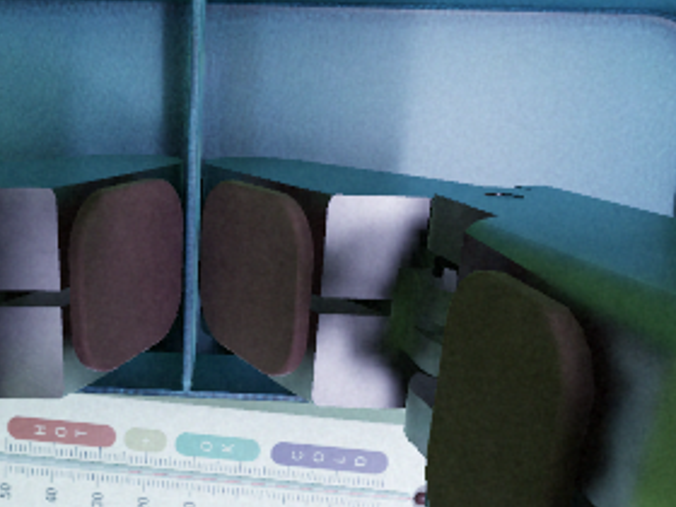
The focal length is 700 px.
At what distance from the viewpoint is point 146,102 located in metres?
0.143

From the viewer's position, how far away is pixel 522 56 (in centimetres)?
15.4

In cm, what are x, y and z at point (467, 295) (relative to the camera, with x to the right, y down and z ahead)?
(1.2, 0.4, 7.3)

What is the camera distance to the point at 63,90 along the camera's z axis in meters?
0.140

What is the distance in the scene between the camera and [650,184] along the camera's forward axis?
0.163 metres

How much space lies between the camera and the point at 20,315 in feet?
0.318

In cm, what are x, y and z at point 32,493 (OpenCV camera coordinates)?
(-6.4, 5.1, 13.6)

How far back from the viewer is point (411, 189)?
0.111 metres

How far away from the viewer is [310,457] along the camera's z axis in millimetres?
144

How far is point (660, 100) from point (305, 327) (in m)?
0.095

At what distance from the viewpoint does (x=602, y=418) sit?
58 mm

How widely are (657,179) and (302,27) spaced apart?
80 millimetres

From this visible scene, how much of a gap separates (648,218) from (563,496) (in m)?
0.040

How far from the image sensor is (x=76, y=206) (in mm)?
99

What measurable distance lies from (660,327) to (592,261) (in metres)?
0.012

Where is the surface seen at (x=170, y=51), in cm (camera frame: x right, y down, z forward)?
(-3.5, -4.1, 14.3)
